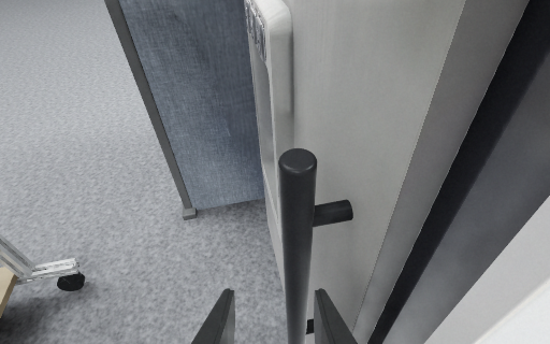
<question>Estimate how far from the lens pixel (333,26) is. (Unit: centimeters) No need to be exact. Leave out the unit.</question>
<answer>10</answer>
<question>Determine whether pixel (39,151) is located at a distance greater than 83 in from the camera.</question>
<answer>nope</answer>
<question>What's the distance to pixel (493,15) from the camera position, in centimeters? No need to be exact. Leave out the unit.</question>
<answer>5</answer>
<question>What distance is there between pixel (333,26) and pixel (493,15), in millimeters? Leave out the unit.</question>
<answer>58</answer>
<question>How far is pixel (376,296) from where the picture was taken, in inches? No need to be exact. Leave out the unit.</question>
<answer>5</answer>
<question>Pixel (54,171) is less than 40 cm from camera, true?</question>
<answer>nope</answer>
